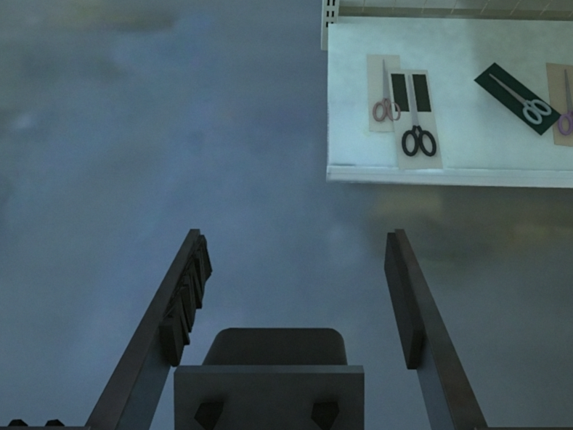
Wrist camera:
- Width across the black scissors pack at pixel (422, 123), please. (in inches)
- 3.3in
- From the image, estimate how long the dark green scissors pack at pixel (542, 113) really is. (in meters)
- 0.165m
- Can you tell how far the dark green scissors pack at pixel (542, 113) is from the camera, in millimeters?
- 783mm
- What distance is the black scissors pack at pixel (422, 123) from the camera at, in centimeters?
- 78.2cm
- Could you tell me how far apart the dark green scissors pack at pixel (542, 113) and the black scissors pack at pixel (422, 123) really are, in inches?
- 9.2in
